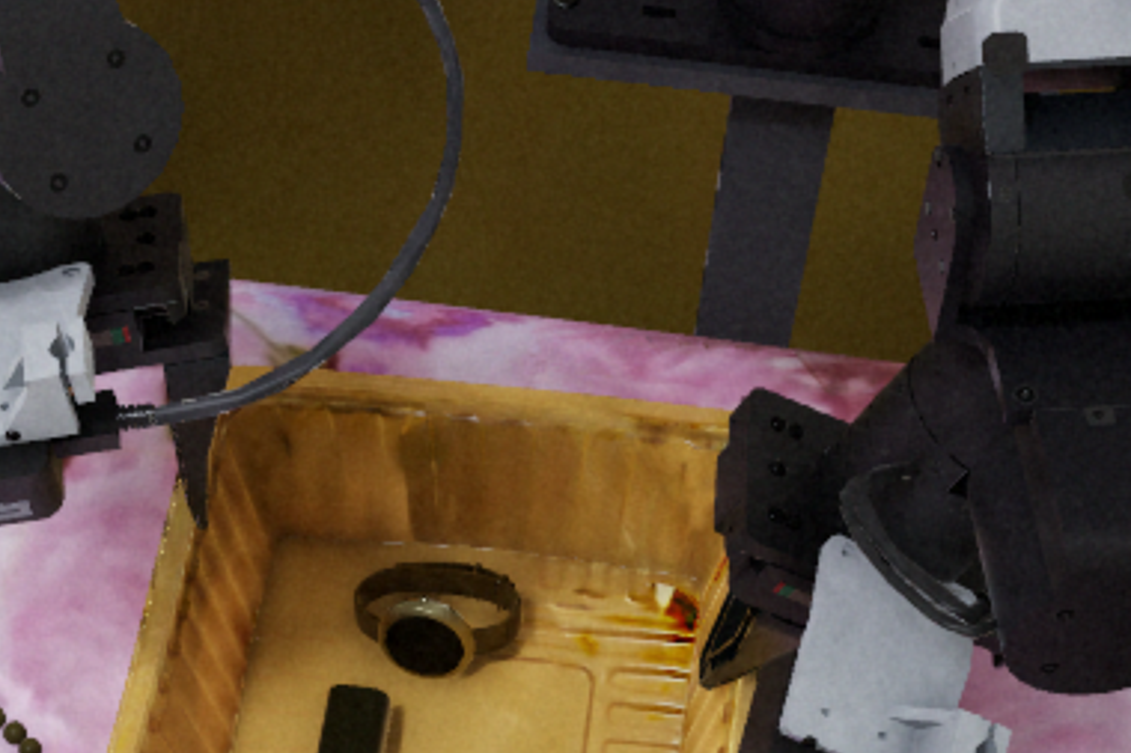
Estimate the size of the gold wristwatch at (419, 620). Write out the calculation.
Real span ≈ 6.0 cm
Edge pixels: (354, 620), (523, 620)
Span in the image = 523 − 354 = 169 px
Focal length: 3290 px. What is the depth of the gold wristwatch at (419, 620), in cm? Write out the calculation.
Depth = focal length × real span / span in the image = 3290 × 6.0 / 169 = 116.8 cm
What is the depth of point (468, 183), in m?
2.02
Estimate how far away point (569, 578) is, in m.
1.19
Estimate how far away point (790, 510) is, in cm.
101.6
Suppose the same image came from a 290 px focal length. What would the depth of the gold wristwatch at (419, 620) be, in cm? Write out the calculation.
Depth = focal length × real span / span in the image = 290 × 6.0 / 169 = 10.3 cm
